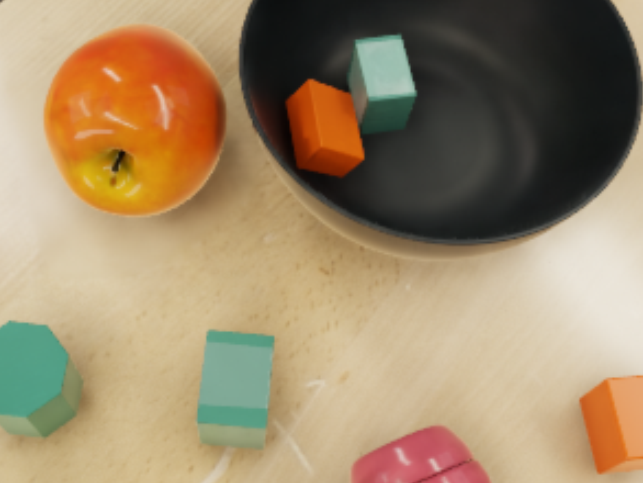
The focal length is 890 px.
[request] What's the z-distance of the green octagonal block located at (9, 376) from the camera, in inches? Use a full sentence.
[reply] The distance from the camera to the green octagonal block located at (9, 376) comes out to 13.3in.
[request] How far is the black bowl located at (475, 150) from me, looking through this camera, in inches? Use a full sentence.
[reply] As far as I can tell, the black bowl located at (475, 150) is 17.1in from the camera.
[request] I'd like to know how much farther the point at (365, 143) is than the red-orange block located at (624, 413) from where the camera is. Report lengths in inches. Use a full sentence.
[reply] Measured from the camera, the point at (365, 143) sits behind the red-orange block located at (624, 413) by 2.9in.
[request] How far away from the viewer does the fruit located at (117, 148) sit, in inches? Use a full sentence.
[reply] Relative to the camera, the fruit located at (117, 148) sits at a depth of 14.1in.
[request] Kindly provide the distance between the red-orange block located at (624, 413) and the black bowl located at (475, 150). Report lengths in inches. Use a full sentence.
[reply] Measured in 3D, the distance from the red-orange block located at (624, 413) to the black bowl located at (475, 150) is 5.6in.
